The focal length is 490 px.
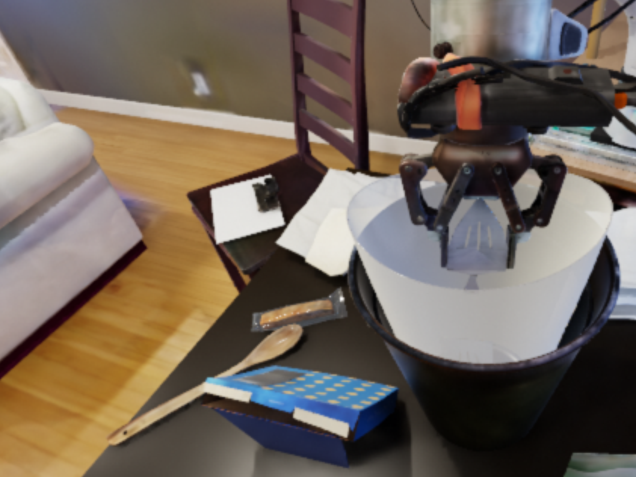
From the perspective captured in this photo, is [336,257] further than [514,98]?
Yes

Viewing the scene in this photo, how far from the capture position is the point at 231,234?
157.6 centimetres

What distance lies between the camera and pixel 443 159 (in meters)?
0.400

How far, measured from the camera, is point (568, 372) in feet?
2.139

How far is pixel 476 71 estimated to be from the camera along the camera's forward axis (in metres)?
0.270

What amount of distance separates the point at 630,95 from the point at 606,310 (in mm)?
211

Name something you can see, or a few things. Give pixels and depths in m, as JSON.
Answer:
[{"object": "dark brown chair", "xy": [305, 168], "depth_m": 1.785}, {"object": "blue box", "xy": [336, 409], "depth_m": 0.550}]

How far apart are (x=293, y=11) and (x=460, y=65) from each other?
1.487 metres

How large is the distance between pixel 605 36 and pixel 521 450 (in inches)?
58.46

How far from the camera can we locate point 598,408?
60.1 cm

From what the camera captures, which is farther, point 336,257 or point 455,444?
point 336,257

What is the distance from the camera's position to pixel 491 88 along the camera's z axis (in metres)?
0.289

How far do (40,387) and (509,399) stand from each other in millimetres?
1883

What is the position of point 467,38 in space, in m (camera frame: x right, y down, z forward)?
(0.104, -0.137, 0.329)

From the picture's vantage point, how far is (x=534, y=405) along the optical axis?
1.620 feet

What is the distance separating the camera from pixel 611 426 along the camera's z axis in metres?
0.578

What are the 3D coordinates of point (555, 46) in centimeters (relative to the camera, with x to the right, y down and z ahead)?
(17.8, -14.5, 34.7)

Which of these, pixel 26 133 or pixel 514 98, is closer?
pixel 514 98
